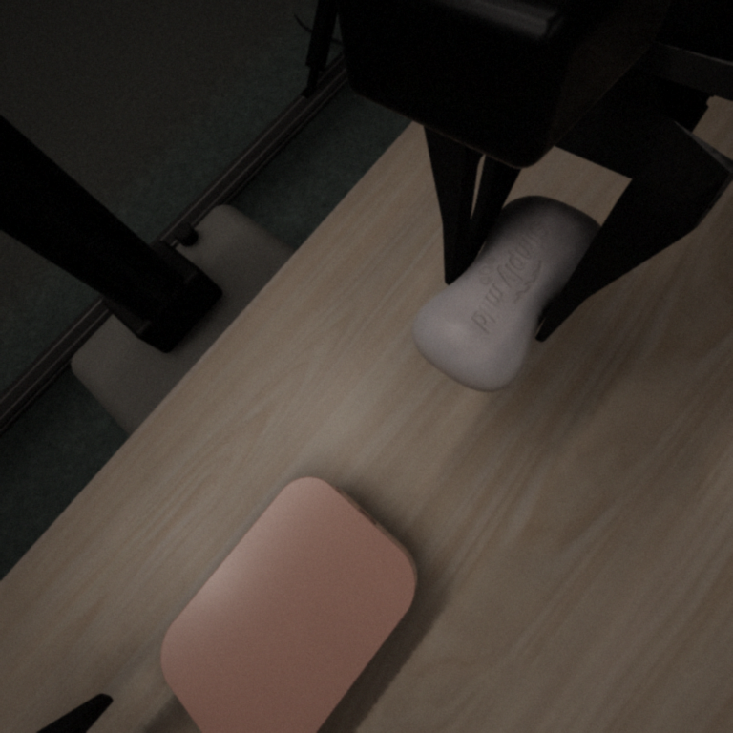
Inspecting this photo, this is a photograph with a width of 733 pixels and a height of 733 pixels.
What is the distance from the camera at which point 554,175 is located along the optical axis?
12.08 inches

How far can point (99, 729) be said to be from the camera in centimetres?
25.0

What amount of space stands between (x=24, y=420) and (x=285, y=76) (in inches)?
46.70

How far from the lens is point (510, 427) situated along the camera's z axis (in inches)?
10.16

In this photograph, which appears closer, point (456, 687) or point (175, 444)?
point (456, 687)

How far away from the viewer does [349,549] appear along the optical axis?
0.222m

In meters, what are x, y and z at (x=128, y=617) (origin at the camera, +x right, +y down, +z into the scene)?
(-0.144, 0.151, 0.268)

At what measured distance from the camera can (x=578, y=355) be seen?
263 millimetres

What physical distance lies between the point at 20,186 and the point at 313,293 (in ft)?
1.397

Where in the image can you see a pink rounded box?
(296, 577)

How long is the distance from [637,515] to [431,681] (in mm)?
135

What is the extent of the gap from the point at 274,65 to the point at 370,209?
4.336 feet

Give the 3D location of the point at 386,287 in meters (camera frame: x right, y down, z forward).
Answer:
(0.013, -0.054, 0.305)

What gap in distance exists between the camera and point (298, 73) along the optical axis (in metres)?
1.313

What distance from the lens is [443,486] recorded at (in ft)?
0.837

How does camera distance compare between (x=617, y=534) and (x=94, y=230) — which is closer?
(x=617, y=534)

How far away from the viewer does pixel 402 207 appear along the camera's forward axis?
1.064 feet

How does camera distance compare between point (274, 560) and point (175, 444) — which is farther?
point (175, 444)
